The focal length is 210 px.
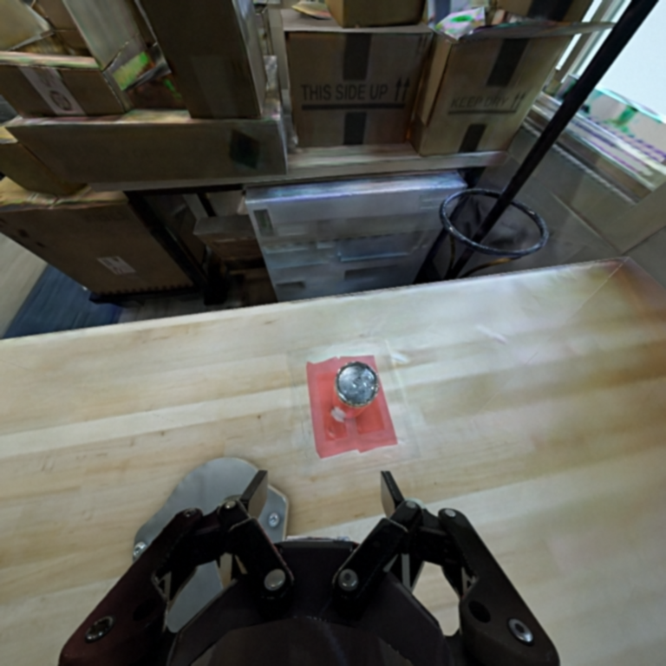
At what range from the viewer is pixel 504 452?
338 millimetres

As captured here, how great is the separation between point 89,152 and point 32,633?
3.274 ft

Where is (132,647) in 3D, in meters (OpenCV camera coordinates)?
(-0.058, 0.092, 0.062)

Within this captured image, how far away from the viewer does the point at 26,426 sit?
13.47 inches

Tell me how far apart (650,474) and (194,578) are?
0.660 metres

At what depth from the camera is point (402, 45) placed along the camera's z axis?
62.4 centimetres

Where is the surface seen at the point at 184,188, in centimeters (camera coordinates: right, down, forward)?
(-54.2, -52.7, 77.2)

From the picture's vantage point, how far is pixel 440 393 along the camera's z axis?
37.9cm

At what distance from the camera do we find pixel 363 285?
1.296 m

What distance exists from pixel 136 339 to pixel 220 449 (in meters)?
0.283

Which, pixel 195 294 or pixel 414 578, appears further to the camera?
pixel 195 294

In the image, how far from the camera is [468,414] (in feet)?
1.193

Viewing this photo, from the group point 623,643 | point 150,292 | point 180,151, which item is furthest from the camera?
point 150,292

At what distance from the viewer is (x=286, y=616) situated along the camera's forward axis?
68mm

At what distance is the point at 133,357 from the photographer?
0.399m

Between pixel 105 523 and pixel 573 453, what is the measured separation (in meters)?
0.701

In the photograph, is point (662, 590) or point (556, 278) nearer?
point (662, 590)
